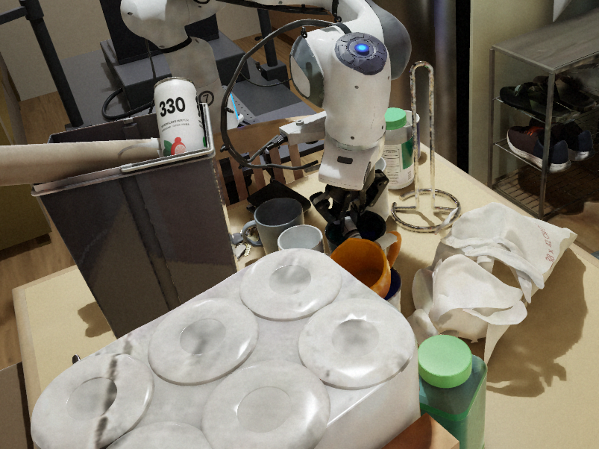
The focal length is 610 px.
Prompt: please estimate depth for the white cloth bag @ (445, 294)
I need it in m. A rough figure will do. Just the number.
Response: 0.9

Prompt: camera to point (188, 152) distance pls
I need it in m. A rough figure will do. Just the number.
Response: 0.8

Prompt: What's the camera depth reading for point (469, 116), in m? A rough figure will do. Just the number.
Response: 2.4

